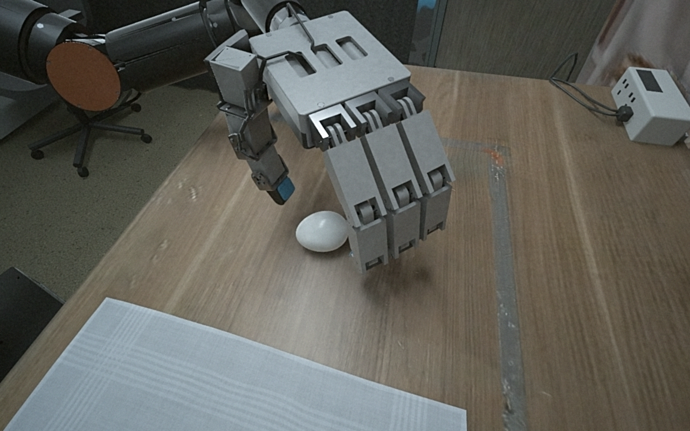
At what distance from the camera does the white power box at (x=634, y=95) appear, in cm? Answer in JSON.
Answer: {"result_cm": 51.1}
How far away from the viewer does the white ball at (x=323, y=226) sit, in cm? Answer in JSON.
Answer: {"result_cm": 35.5}
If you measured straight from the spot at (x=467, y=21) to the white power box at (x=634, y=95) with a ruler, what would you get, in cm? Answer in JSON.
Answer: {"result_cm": 138.4}
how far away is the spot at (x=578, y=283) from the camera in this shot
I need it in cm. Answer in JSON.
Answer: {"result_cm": 35.8}
